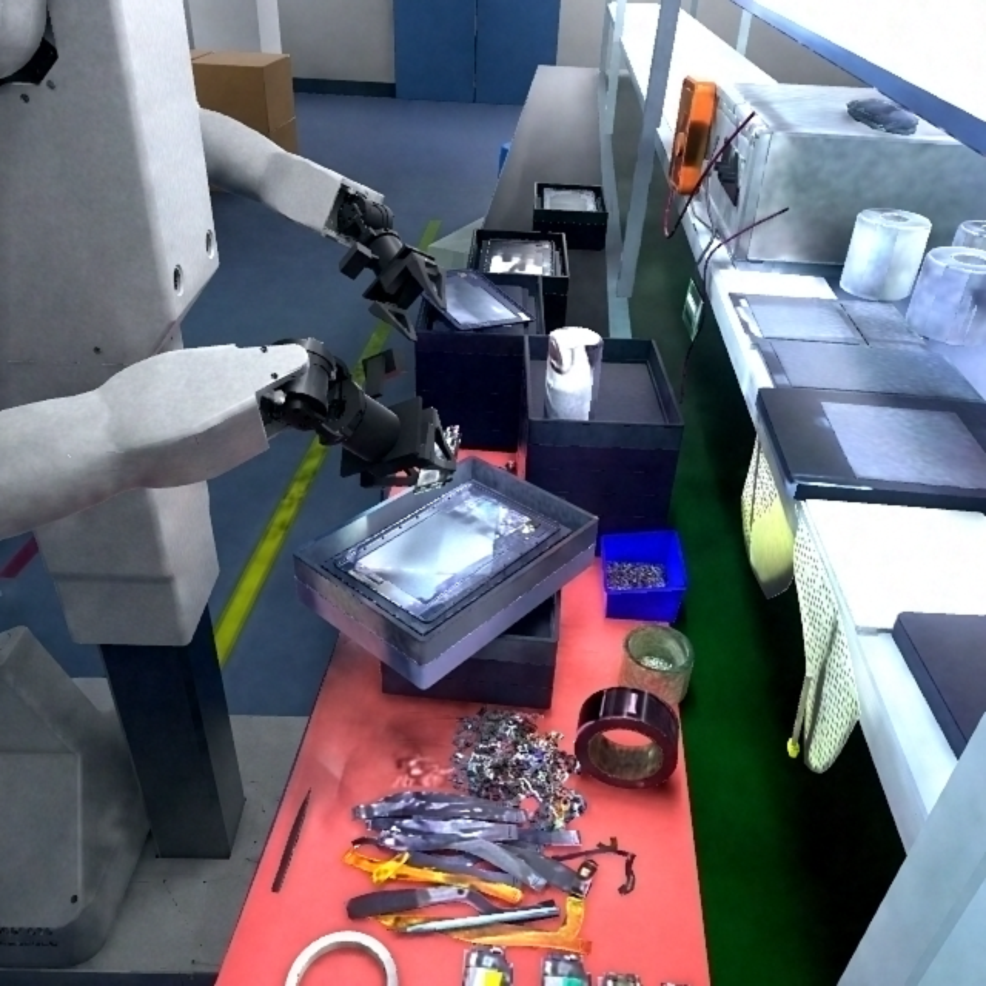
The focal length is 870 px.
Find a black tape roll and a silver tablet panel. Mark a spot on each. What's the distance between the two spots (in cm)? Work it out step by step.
Black tape roll: at (635, 774), depth ≈ 98.1 cm
Silver tablet panel: at (444, 561), depth ≈ 103.2 cm
Offset across the image ≈ 32.2 cm
Depth offset = 103.2 − 98.1 = 5.1 cm
Distance = √(offset across the image² + depth offset²) = √(32.2² + 5.1²) = 32.6 cm
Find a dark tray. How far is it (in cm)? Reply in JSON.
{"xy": [413, 670], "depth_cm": 92.7}
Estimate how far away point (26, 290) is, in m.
0.87
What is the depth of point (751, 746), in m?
1.05
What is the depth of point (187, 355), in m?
0.77
